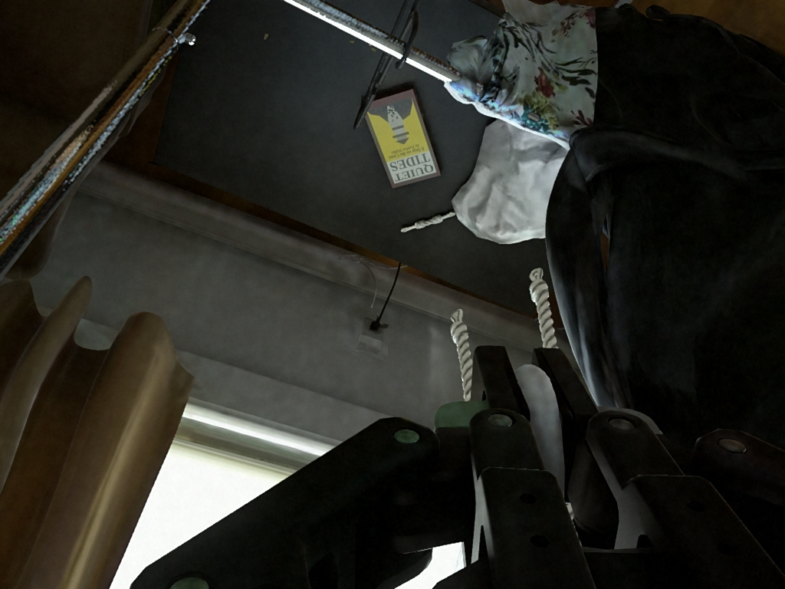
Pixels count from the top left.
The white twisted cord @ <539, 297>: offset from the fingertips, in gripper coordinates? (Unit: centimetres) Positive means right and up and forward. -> (9, -11, 38)
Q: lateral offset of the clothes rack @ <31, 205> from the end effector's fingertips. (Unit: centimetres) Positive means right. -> -23
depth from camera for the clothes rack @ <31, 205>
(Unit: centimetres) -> 35
